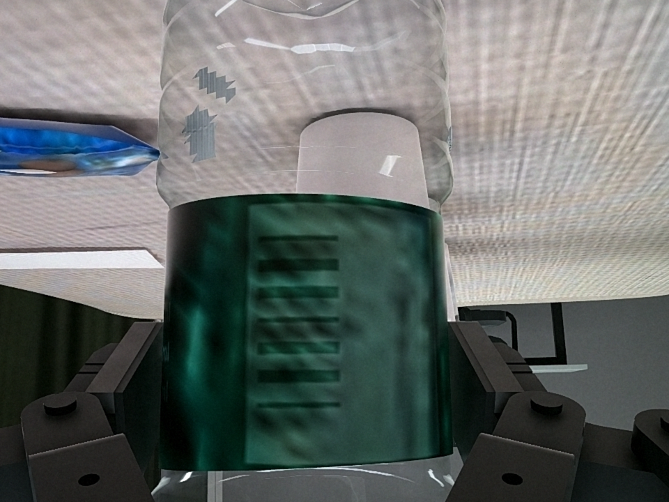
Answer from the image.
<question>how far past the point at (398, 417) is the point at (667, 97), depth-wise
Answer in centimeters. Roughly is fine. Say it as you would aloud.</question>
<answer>fifteen centimetres</answer>
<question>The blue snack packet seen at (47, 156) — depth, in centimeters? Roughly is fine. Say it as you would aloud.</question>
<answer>twenty-six centimetres</answer>
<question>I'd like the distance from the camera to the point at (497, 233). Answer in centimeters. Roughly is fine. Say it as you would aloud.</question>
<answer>forty-nine centimetres</answer>
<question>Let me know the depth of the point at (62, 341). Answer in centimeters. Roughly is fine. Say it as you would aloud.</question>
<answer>one hundred sixteen centimetres</answer>
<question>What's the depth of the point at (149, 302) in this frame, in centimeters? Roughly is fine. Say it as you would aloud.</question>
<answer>eighty centimetres</answer>
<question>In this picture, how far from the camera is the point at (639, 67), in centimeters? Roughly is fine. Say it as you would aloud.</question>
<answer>twenty-four centimetres</answer>
